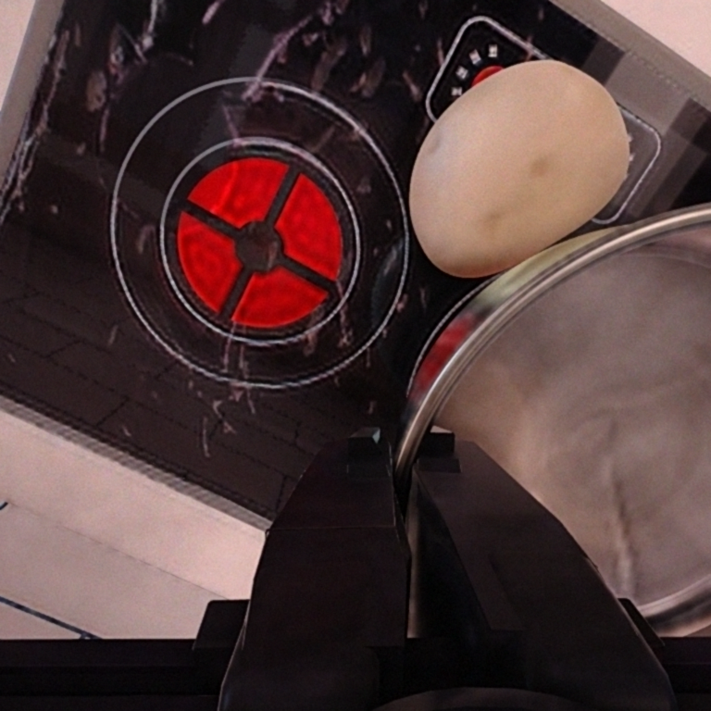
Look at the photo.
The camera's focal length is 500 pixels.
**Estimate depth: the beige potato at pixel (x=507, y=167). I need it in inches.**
4.4in

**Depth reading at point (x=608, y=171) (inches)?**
4.6in

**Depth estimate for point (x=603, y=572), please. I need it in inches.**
4.4in

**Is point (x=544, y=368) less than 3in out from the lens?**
no

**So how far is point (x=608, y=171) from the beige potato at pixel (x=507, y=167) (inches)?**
1.0in

